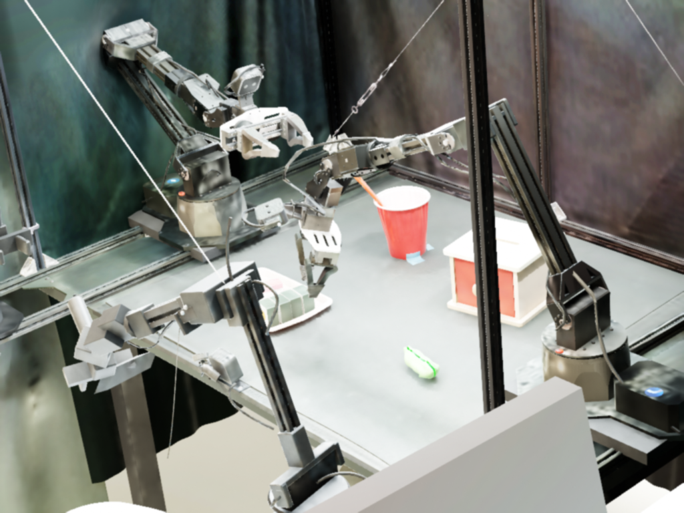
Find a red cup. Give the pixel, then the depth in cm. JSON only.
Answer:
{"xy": [407, 220], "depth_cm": 260.2}

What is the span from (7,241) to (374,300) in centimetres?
63.3

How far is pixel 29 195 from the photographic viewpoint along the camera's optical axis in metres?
2.67

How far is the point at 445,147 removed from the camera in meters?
2.09

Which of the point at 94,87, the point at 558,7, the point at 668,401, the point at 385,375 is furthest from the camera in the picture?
the point at 94,87

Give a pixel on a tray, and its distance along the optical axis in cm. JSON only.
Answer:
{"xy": [323, 300], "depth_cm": 252.4}

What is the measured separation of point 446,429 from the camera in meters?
2.13

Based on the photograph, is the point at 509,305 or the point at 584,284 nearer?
the point at 584,284

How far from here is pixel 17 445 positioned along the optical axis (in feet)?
9.22

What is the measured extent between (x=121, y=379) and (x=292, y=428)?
0.38 m

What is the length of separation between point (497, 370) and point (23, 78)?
121.8cm

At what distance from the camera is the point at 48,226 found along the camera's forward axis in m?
2.74

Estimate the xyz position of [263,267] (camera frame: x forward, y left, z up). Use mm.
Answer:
(2683, 145, -20)

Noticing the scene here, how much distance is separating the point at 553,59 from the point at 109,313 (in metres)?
1.05

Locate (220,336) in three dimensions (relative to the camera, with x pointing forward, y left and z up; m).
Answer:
(2.458, 0.206, -0.135)

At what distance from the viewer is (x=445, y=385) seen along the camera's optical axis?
7.357 ft

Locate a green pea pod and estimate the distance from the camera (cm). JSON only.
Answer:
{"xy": [419, 369], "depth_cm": 225.4}

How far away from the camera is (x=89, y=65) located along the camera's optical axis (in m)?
2.75

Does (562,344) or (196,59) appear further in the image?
(196,59)

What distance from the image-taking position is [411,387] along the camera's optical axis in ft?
7.37
